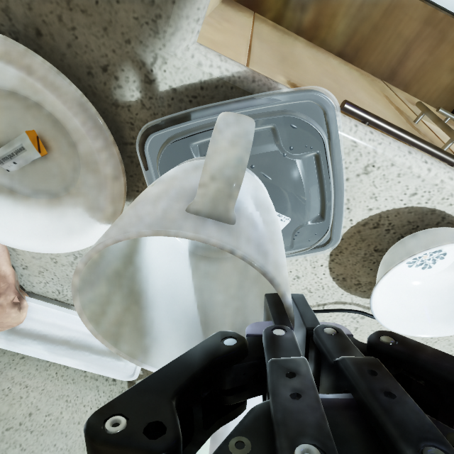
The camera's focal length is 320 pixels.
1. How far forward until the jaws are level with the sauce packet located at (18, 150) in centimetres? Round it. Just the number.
17
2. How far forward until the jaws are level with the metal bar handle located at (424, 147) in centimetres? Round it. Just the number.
23
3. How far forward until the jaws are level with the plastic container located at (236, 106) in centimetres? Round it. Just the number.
8
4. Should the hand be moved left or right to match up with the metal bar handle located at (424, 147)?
right
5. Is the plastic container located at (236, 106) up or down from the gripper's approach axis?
up
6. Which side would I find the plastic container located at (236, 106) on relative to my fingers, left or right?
left
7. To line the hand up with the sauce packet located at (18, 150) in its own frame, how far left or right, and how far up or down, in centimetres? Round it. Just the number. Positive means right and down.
(-23, -9)
